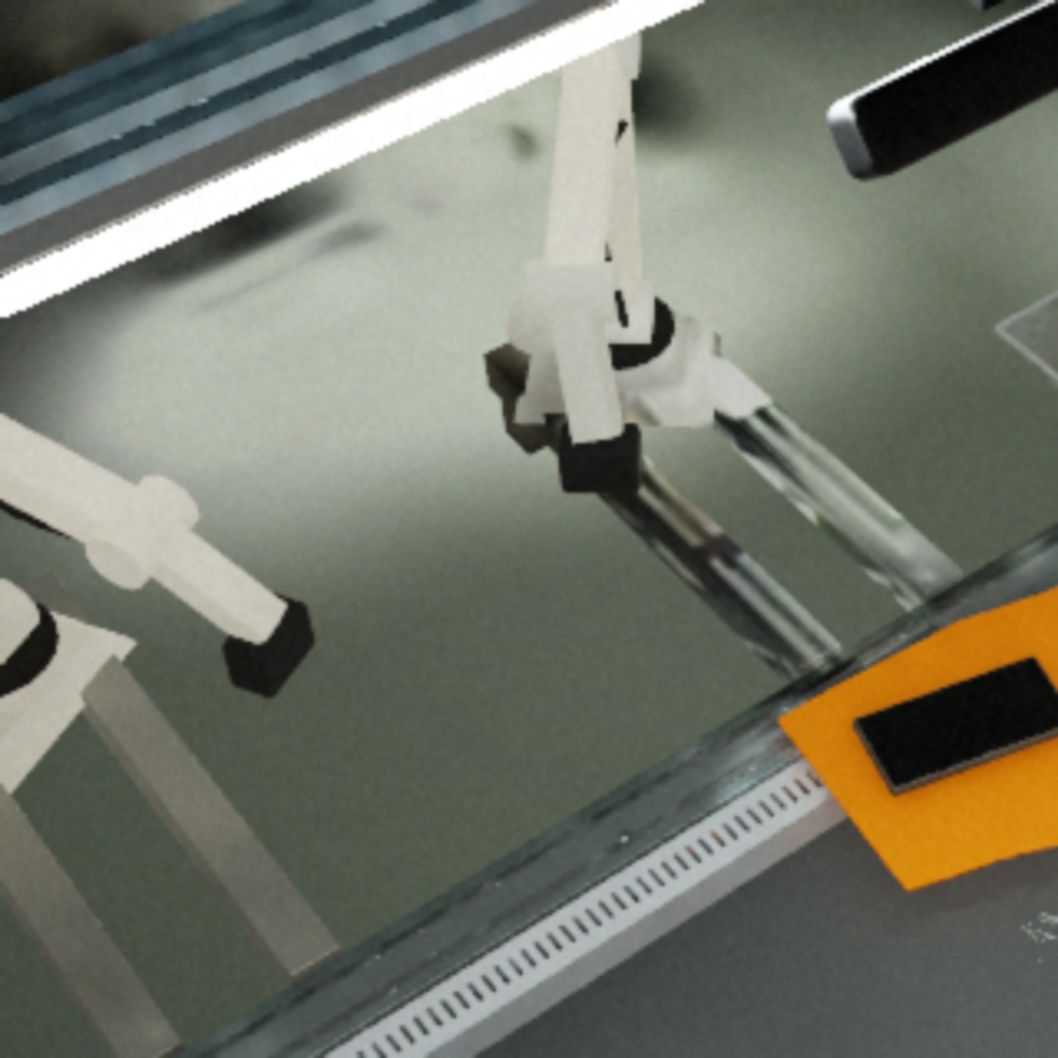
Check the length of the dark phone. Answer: about 16cm
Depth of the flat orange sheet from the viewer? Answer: about 180cm
